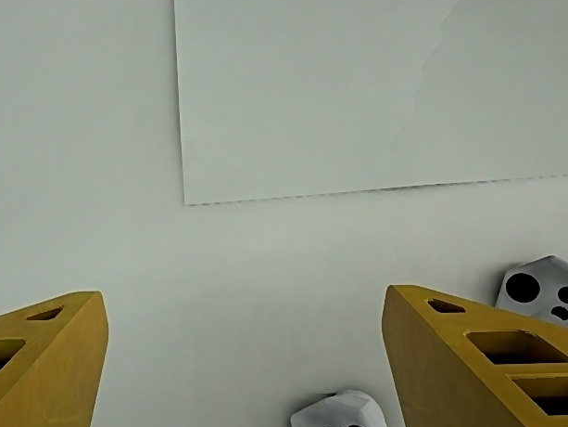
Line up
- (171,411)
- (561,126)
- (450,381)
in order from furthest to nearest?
(561,126) → (171,411) → (450,381)

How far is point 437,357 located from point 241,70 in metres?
0.270

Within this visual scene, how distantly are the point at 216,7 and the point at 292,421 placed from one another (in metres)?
0.272

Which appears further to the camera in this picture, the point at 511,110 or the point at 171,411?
the point at 511,110

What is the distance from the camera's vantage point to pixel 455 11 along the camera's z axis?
1.108 ft

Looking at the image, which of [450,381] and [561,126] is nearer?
[450,381]

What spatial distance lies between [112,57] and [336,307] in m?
0.226

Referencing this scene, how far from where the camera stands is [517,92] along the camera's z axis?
1.090ft

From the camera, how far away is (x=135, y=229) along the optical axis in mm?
293

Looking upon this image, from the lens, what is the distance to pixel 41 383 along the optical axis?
2.79 inches

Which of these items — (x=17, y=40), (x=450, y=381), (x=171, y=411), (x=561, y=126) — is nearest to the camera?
(x=450, y=381)

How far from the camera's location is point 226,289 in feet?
0.964

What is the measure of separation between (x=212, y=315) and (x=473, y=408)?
9.22 inches

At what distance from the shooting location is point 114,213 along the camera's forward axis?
11.54 inches

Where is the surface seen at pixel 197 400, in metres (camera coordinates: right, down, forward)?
(-0.052, 0.108, 0.283)

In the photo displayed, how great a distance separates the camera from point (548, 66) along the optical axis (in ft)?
1.108

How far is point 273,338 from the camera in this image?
0.292 m

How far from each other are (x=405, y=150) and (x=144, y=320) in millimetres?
200

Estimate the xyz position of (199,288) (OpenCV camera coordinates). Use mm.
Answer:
(-54, 46, 292)

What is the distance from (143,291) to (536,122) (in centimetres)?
28.5

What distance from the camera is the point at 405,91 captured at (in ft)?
1.061

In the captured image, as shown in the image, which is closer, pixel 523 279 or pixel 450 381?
pixel 450 381

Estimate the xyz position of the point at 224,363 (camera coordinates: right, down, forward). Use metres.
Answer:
(-0.037, 0.088, 0.287)
